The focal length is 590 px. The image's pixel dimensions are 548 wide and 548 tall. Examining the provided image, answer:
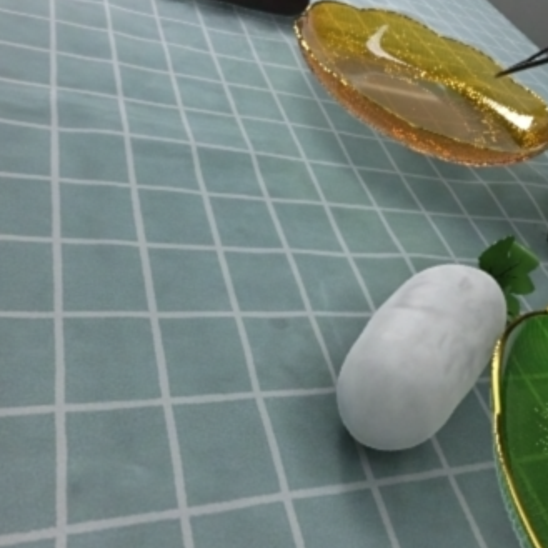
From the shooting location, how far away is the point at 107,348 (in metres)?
0.259

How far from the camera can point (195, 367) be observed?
0.264m

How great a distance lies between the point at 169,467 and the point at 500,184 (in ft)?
1.212

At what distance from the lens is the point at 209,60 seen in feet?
1.602

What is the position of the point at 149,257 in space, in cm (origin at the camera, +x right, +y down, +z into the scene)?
(-6.1, -0.8, 30.6)

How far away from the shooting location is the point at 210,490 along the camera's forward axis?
0.224 metres

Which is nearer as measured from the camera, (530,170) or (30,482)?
(30,482)

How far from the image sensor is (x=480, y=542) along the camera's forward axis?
23.6cm

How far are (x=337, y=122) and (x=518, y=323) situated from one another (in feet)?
0.823

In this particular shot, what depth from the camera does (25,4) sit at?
1.519ft

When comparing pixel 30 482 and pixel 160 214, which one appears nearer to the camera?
pixel 30 482

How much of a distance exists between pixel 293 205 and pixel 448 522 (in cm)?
20.9

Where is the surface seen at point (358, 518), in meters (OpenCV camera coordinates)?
(0.034, 0.098, 0.230)

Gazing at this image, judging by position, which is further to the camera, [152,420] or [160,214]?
[160,214]

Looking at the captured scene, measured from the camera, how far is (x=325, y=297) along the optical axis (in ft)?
1.049

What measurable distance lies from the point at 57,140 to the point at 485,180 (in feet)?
1.053

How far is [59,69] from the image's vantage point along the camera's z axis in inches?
16.18
